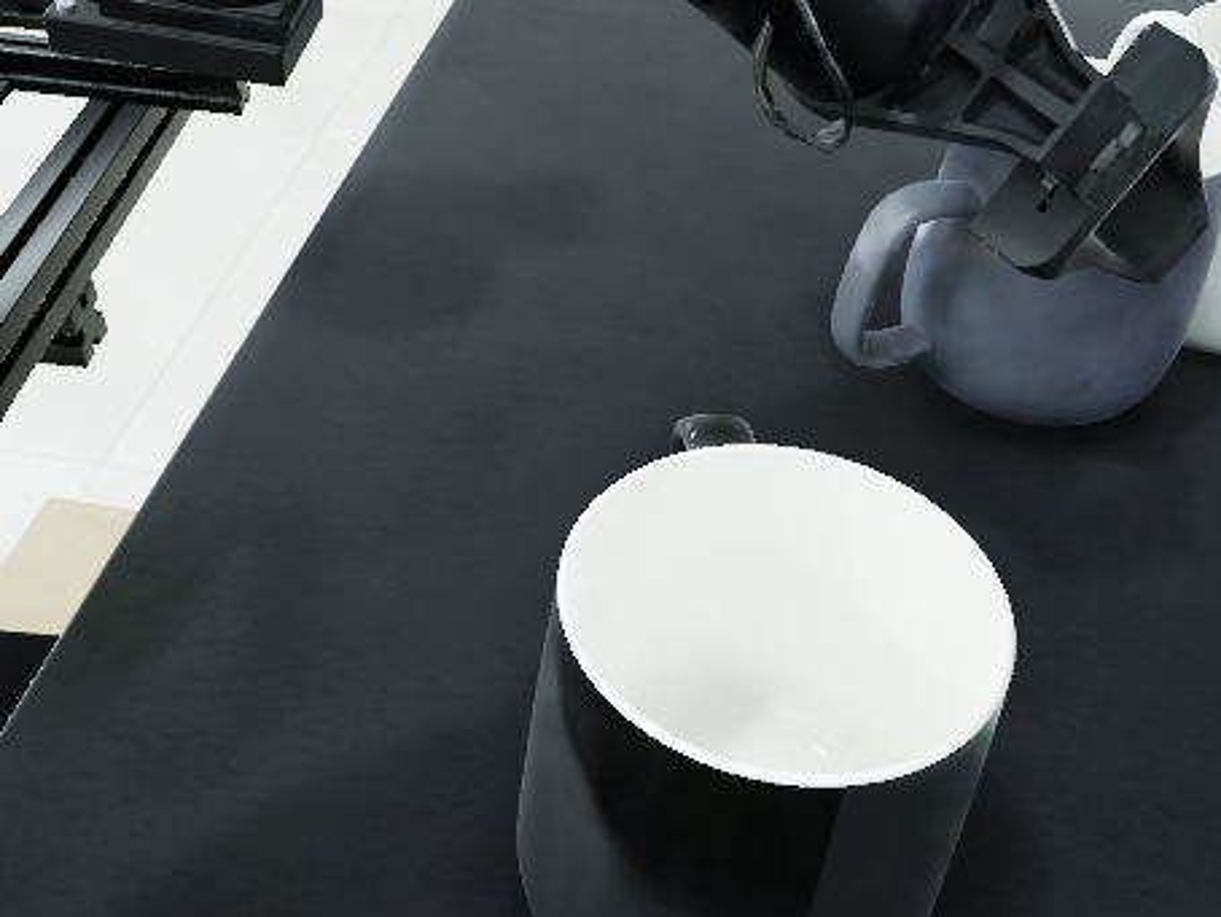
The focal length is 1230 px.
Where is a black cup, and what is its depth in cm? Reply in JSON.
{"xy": [759, 719], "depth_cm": 30.3}
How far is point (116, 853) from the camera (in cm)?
26.9
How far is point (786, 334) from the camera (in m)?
0.425
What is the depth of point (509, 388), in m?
0.390
